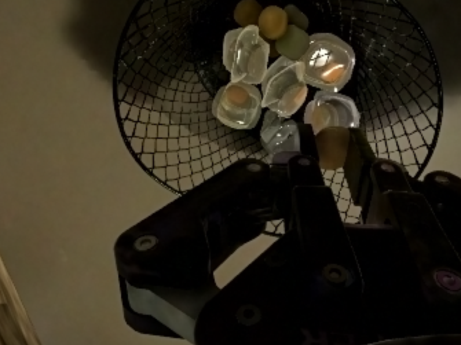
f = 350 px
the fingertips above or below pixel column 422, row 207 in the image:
above
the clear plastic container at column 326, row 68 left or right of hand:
right
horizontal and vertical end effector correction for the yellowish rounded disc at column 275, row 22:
1 inch to the left, 2 inches up
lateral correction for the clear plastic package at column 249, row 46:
left
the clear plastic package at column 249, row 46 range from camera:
10 inches
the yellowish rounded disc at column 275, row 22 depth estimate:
11 inches
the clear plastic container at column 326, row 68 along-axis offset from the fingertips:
4 inches
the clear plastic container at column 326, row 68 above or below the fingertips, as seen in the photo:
above
